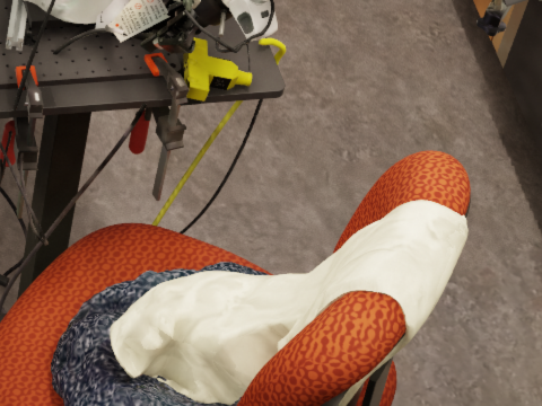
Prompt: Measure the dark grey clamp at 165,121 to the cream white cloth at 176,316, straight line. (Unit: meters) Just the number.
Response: 0.37

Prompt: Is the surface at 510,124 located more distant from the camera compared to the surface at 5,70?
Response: Yes.

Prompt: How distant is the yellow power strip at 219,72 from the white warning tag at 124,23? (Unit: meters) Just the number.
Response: 0.16

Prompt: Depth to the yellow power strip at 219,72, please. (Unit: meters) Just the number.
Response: 3.13

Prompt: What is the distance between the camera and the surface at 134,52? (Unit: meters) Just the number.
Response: 3.15

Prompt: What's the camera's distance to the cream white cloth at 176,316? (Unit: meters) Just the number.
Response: 2.90

